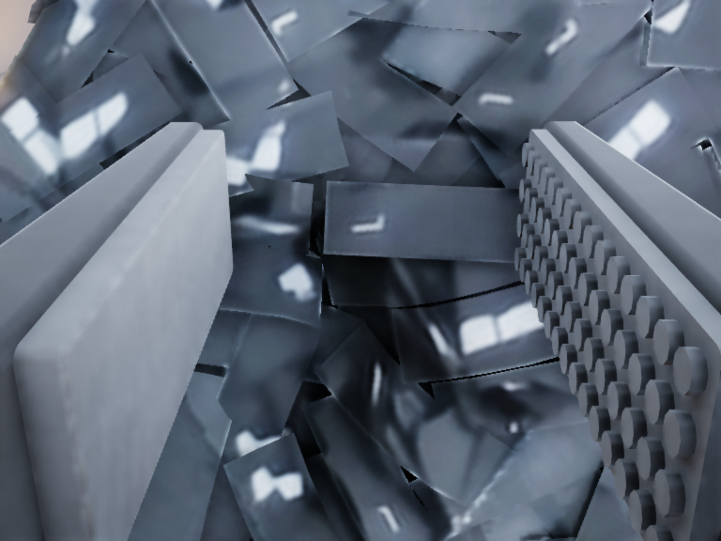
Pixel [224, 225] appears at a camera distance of one hundred eight millimetres.
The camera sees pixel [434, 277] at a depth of one hundred twenty-three millimetres.
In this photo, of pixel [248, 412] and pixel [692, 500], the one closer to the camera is pixel [692, 500].
